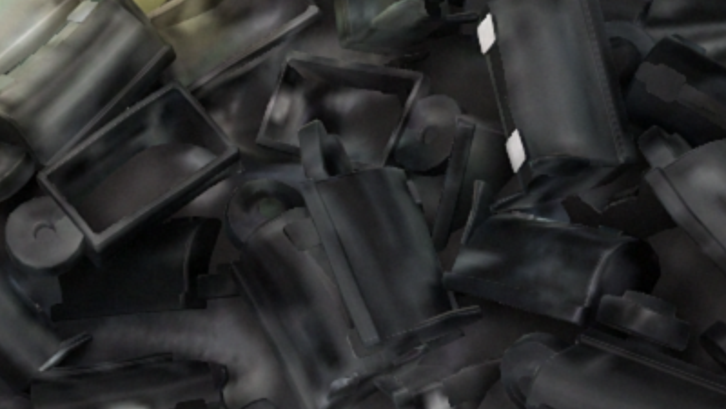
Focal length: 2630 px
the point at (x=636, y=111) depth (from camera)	355 mm
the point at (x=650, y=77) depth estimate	353 mm
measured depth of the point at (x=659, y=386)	325 mm
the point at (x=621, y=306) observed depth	333 mm
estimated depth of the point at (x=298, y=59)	387 mm
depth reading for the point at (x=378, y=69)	377 mm
